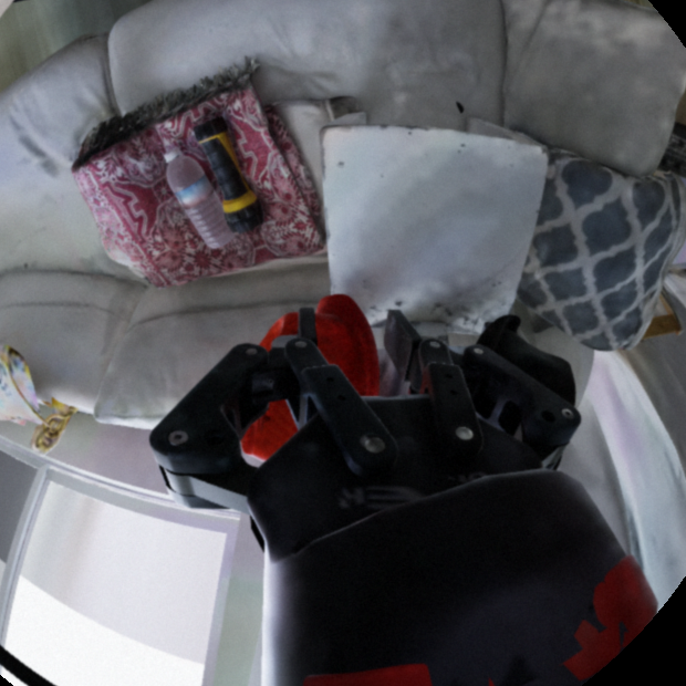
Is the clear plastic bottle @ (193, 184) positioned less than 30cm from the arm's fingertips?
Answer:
no
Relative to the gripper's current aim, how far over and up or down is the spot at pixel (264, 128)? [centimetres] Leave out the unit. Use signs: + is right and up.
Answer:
[-6.8, 15.3]
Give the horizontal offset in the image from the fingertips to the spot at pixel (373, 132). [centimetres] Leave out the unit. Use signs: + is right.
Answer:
5.7
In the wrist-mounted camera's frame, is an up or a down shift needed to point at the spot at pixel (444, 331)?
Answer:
down
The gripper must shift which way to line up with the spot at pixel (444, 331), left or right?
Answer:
right
